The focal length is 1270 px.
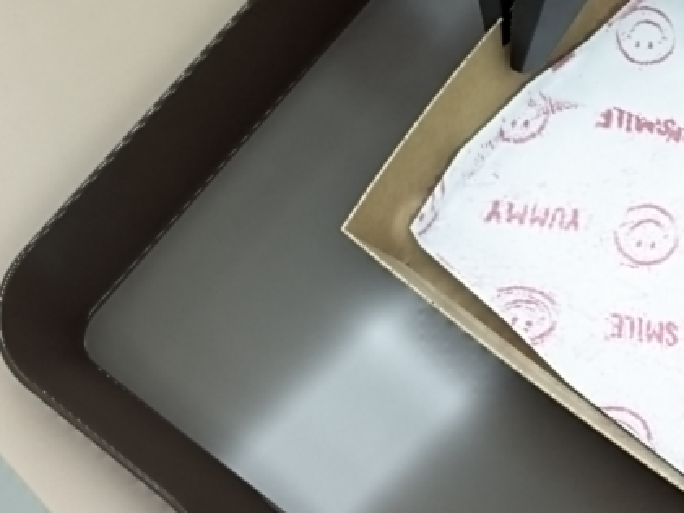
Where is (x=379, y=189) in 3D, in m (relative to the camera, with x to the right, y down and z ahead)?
(0.010, -0.017, 0.327)

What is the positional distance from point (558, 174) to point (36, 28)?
0.18m

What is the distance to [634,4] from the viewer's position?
0.37 metres

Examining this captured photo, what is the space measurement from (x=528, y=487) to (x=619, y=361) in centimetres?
4.2

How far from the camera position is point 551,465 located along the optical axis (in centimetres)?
34.3

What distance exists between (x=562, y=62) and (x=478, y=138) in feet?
0.12

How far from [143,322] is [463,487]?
4.18 inches

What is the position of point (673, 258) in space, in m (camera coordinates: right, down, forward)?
(0.091, 0.001, 0.347)

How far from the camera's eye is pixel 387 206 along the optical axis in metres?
0.33

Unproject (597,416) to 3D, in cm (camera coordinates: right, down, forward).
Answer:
(6.6, 4.1, 32.5)

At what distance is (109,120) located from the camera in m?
0.41

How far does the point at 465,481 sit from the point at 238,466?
2.50 inches

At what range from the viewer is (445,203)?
348mm

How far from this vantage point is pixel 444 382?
356mm

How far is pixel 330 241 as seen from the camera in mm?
378

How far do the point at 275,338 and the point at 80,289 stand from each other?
5.9 centimetres

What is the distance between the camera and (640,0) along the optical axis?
368mm

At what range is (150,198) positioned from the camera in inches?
15.00
